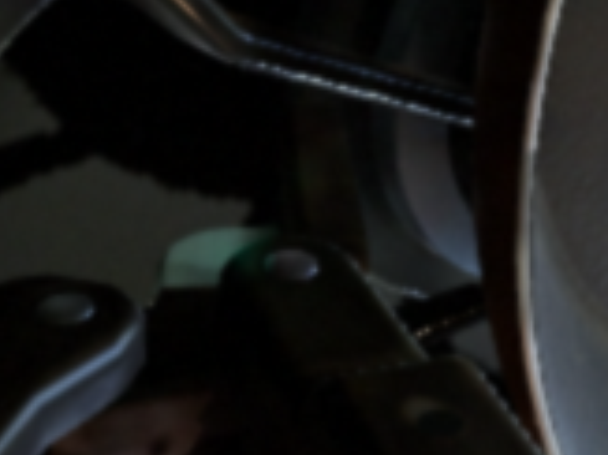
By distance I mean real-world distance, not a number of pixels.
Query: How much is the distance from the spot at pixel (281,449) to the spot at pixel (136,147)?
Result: 140mm
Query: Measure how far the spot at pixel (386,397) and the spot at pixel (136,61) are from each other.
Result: 162mm
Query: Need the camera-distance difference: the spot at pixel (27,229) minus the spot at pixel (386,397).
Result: 155mm
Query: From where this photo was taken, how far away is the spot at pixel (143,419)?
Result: 118mm
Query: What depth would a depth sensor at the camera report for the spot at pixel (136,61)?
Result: 252mm
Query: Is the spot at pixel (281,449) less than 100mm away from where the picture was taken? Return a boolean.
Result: false
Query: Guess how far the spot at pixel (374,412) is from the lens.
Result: 97mm
